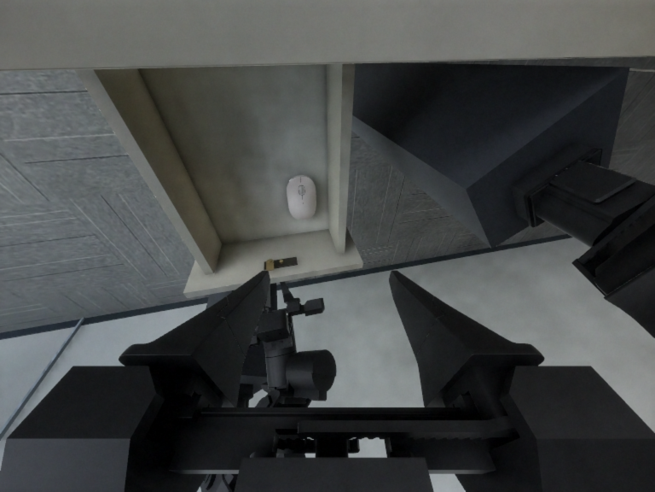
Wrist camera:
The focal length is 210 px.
the white mouse seen at (306, 192) camera range:
40.0 cm
point (235, 466) depth estimate:
6.9 cm
distance between point (235, 466) and point (350, 49):
20.2 cm
